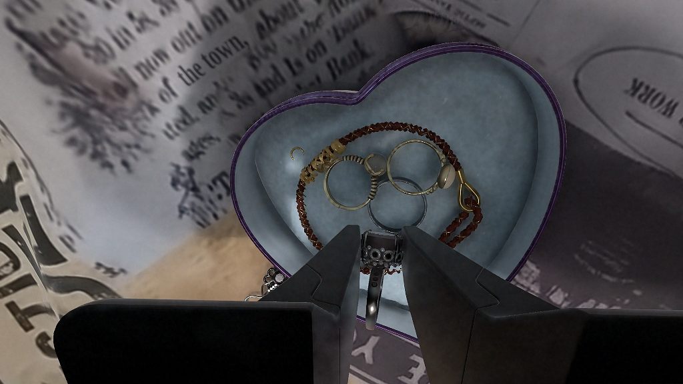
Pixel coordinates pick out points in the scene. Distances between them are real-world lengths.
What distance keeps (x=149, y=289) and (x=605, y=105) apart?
195 millimetres

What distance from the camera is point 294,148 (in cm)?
12.6

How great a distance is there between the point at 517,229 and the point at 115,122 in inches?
5.93

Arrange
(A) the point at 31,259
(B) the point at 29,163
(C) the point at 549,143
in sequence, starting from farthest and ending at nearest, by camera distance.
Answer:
1. (A) the point at 31,259
2. (B) the point at 29,163
3. (C) the point at 549,143

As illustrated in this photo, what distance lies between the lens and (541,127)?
0.112 meters

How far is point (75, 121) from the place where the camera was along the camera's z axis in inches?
4.73

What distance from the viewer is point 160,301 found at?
0.037 meters

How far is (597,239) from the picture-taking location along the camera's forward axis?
0.133 meters

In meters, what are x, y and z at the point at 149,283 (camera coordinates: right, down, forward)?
(-0.085, 0.041, 0.153)

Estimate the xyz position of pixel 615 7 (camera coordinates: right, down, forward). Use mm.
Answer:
(87, -59, 110)

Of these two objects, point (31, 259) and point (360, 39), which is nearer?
point (360, 39)

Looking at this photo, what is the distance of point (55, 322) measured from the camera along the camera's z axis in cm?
16.3

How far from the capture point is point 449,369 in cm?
7.0

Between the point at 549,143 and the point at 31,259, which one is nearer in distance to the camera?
the point at 549,143

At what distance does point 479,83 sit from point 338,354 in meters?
0.093

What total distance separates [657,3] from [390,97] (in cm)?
8.6

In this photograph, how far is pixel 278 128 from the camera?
12.7cm
